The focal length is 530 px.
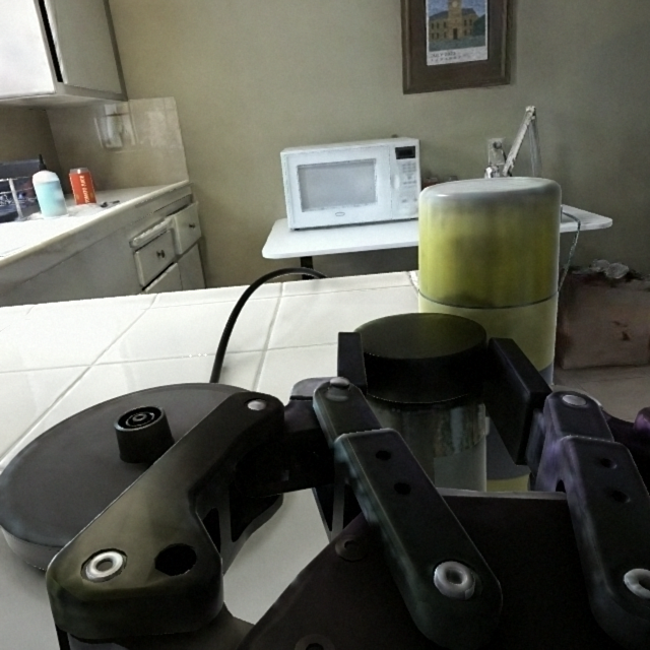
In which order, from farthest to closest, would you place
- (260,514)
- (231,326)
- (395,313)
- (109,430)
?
(395,313) → (231,326) → (109,430) → (260,514)

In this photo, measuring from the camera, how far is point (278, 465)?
118mm

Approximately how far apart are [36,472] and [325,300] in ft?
1.161

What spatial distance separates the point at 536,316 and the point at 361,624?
0.508 ft

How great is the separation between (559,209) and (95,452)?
0.856ft

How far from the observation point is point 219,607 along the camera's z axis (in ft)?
0.253

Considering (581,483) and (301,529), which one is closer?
(581,483)

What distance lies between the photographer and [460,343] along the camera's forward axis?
159 mm

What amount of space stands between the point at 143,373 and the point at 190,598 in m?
0.390

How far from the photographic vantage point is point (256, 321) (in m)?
0.536

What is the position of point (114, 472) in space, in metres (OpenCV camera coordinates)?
(-0.109, 0.076, 0.275)

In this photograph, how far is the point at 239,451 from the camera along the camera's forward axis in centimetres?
10.4

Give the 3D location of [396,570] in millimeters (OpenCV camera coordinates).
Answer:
(10, 34, 75)

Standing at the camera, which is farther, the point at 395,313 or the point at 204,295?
the point at 204,295

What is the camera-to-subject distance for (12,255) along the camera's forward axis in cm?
105.2

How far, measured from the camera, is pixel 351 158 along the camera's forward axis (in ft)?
6.674

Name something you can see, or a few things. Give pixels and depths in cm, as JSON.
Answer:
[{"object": "white microwave", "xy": [310, 178], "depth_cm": 205.5}, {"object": "dish rack", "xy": [6, 217], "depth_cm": 154.5}, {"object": "soap bottle", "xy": [54, 207], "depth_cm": 153.1}, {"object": "red can", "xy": [81, 175], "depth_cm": 175.2}, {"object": "black cord", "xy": [272, 274], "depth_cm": 54.7}]

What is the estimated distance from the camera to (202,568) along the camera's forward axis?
7.5 cm
